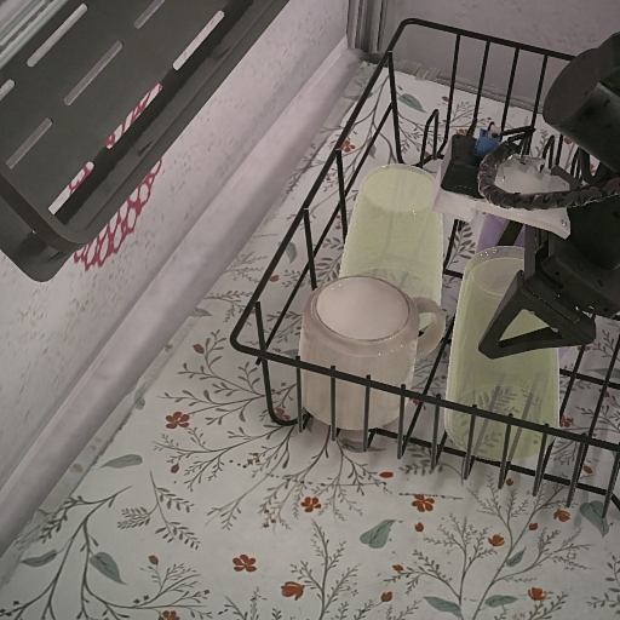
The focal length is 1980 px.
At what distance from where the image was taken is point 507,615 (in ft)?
4.46

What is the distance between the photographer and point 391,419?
1453mm

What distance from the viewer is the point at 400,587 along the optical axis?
1.37 meters

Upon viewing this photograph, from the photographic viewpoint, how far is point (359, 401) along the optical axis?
56.07 inches

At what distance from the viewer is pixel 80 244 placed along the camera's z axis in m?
1.06

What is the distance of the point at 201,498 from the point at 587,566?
0.914 ft

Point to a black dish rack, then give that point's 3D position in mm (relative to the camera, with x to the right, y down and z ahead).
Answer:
(478,412), at (114, 69, 1337)

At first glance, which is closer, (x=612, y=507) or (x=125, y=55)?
(x=125, y=55)

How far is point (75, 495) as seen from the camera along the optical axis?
1.42 metres

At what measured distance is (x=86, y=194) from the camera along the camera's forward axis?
1139mm

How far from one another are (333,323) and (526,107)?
0.51 meters

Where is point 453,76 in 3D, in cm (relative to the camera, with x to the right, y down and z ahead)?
(12.3, -19.9, 169.4)

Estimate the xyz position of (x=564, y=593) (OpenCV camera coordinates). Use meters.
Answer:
(0.177, 0.197, 1.379)

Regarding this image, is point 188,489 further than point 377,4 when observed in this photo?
No

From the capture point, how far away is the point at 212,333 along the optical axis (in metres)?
1.55

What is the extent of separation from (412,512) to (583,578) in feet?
0.43

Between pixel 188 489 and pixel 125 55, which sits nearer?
pixel 125 55

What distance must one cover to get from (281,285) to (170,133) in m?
0.47
